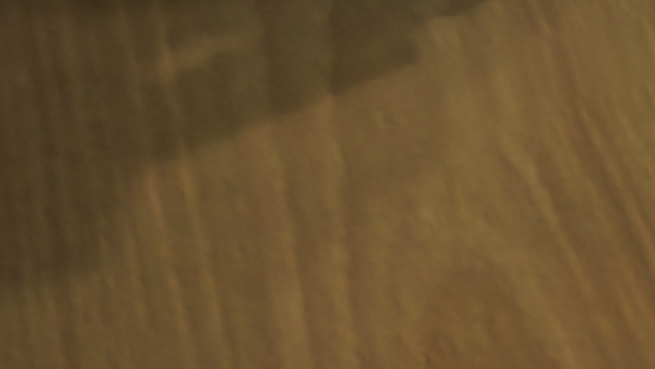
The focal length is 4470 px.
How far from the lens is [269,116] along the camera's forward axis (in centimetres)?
95.0

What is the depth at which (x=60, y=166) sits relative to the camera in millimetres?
939

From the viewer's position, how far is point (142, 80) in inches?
37.87

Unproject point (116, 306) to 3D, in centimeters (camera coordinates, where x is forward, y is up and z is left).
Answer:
(90.2, -2.4, 4.3)

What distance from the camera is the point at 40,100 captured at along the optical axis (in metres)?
0.957

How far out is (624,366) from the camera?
88.2 centimetres

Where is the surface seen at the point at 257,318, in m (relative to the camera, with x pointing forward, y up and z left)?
(0.897, -0.027, 0.014)

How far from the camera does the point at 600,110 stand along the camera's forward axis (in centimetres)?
94.8

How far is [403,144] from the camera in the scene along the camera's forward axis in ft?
3.087

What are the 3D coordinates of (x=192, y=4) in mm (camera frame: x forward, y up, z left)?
(984, 39, 30)

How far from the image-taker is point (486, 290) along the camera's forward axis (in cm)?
90.2

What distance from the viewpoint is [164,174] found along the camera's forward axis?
0.935 metres
